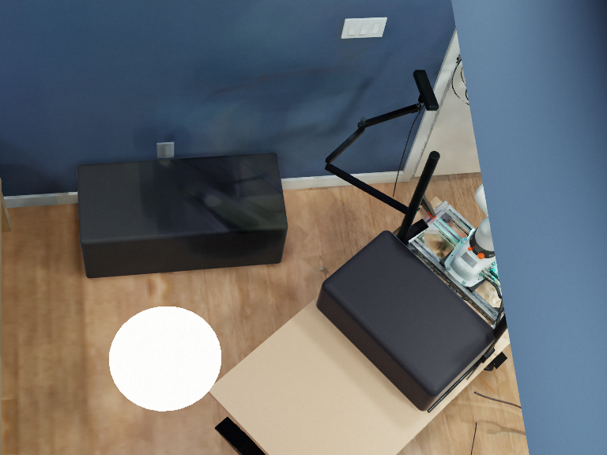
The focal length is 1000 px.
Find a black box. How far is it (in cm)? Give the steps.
Location: (144, 197)
Edges: (79, 221), (285, 206)
Apparent size = √((285 − 79)² + (221 − 206)²) = 207 px
Real size ≈ 87.4 cm
Distance from the camera = focal length × real size / apparent size = 1000 × 87.4 / 207 = 422.2 cm
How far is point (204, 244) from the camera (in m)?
4.302
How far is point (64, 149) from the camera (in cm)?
423.8
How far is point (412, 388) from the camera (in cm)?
346.4
